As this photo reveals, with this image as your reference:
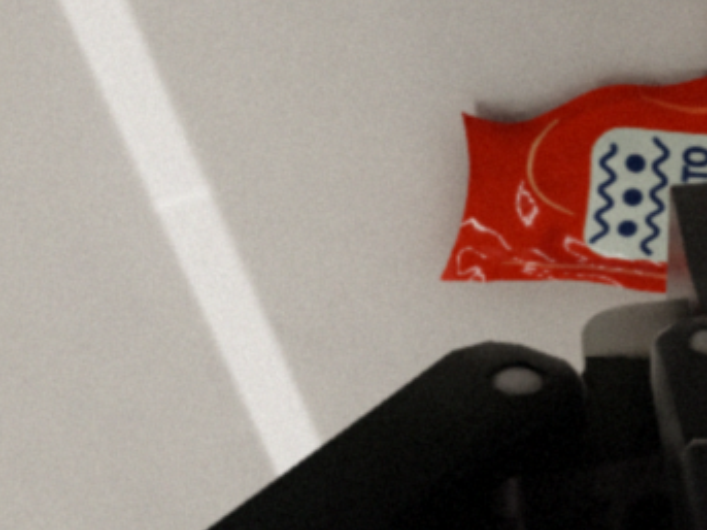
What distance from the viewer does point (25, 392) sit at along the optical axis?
0.774 ft

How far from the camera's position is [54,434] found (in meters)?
0.239

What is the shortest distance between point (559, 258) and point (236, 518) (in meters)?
0.111

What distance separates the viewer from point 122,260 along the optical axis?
0.223 m

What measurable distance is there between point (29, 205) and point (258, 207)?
3.6cm

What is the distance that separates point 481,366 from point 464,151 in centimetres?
9.0

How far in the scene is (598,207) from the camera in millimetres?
202

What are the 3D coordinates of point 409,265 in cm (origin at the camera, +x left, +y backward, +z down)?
(-0.9, -21.7, 0.0)

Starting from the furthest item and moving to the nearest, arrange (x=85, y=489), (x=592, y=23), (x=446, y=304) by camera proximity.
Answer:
1. (x=85, y=489)
2. (x=446, y=304)
3. (x=592, y=23)

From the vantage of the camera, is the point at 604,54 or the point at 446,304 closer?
the point at 604,54

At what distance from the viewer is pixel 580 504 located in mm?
120

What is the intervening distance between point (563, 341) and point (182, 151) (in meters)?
0.067

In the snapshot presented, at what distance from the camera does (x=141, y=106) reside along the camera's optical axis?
211 mm

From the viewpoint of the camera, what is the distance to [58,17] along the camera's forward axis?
207 millimetres

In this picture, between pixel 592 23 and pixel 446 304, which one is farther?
pixel 446 304

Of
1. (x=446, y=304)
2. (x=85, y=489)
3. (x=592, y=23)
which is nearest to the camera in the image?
(x=592, y=23)

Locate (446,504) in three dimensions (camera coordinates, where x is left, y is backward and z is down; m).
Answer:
(-0.007, -0.109, 0.019)

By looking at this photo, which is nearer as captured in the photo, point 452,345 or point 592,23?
point 592,23

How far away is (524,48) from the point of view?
20.0 centimetres

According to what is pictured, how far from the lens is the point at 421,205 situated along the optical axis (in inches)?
8.38

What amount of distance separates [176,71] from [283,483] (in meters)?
0.111

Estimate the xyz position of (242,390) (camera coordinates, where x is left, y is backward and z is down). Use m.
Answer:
(0.018, -0.231, 0.020)

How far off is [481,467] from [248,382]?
122 mm
